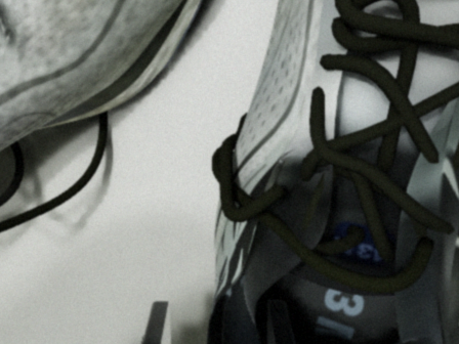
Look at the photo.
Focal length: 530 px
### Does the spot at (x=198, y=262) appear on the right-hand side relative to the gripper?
no

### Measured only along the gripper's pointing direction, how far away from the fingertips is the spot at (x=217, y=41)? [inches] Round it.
Still 2 in.

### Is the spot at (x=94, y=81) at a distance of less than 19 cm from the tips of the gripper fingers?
yes

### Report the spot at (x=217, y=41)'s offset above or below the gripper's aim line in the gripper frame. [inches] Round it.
It's 4 in up in the gripper's frame.

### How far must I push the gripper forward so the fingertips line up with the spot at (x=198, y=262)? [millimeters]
60 mm in the pointing direction.

